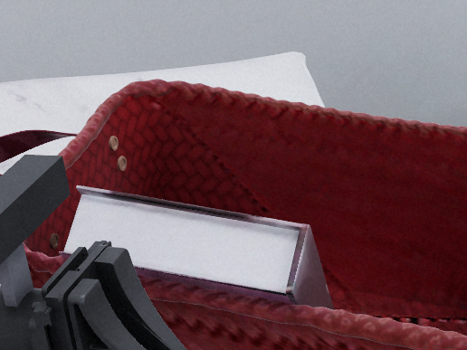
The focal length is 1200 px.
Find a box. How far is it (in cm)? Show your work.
Position in the image: (245, 261)
Edges: (72, 225), (322, 268)
Size in the image = √((322 − 72)² + (268 − 225)²) = 254 px
Real size ≈ 16.5 cm
Depth = focal length × real size / size in the image = 1200 × 16.5 / 254 = 78.0 cm
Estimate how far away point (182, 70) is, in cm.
136.4
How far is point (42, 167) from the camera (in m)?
0.685
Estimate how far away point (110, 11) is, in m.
2.133
